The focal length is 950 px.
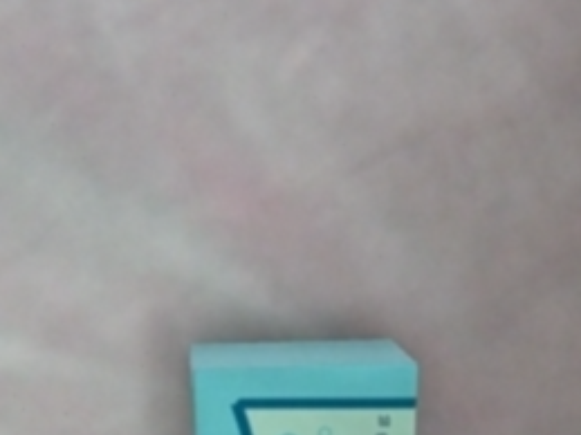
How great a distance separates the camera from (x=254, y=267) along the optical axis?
0.289m

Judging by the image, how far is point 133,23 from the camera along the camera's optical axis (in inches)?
11.17

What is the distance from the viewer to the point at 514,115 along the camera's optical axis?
0.285 metres

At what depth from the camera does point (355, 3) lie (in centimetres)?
28.3

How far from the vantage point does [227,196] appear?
0.287 metres

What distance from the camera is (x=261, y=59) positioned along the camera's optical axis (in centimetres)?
28.4

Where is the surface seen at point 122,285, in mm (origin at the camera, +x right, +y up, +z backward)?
(-52, -21, -289)

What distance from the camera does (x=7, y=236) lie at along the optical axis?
28.8 centimetres

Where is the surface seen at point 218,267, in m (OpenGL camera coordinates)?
(-0.022, -0.016, -0.289)

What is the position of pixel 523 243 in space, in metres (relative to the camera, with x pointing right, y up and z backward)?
(0.070, -0.008, -0.288)

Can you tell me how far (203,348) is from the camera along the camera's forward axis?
0.927 feet

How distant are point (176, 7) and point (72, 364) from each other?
0.367 feet

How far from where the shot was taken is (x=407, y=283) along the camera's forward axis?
0.948 feet
